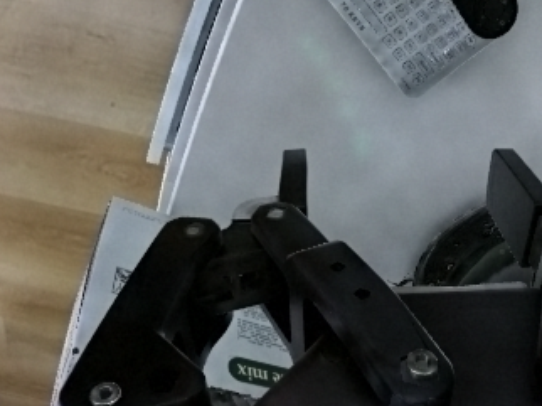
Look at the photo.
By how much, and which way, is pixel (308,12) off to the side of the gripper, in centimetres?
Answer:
2.9 cm left
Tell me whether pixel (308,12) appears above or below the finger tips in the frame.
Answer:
above
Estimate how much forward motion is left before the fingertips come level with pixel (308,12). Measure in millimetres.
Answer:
158 mm
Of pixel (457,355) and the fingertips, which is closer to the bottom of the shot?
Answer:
pixel (457,355)
